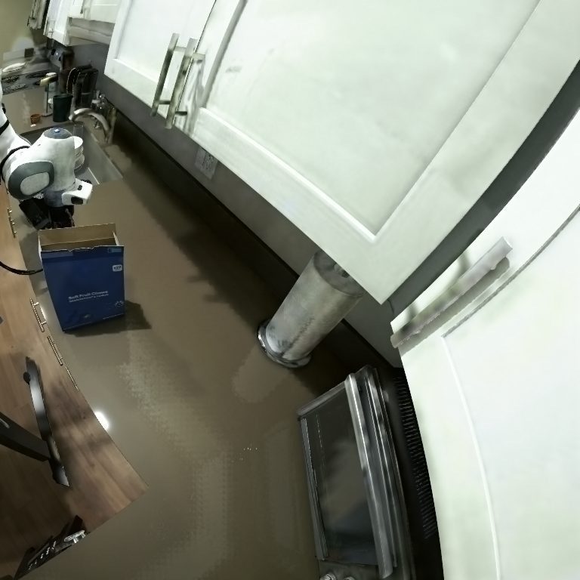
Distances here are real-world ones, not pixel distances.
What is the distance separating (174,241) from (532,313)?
2.977 feet

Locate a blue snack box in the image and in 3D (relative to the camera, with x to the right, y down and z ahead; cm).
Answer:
[88,266], at (-38.7, -4.4, 46.3)

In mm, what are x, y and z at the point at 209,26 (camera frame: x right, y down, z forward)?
(-123, -404, 302)

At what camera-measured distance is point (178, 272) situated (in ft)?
2.614

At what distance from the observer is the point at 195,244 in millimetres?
896

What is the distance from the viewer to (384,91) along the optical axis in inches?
9.32

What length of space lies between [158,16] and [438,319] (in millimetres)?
718

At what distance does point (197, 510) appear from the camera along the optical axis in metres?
0.435

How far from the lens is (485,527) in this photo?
13.4 centimetres

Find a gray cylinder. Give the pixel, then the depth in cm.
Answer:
[311, 321], 60.6 cm

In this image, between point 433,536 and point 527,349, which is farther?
point 433,536

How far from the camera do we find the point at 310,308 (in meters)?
0.586

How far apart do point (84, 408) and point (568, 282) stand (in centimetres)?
169.9

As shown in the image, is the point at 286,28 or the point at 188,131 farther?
the point at 188,131

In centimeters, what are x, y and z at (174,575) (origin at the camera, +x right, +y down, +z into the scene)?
(-21.8, 53.7, 32.2)

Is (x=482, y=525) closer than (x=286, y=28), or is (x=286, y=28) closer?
(x=482, y=525)

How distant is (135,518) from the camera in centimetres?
37.3

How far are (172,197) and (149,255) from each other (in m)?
0.326

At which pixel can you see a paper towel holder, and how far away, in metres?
(304, 361), 0.767 metres

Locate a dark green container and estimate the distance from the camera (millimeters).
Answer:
(65, 100), 960 millimeters

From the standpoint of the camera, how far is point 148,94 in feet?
1.456
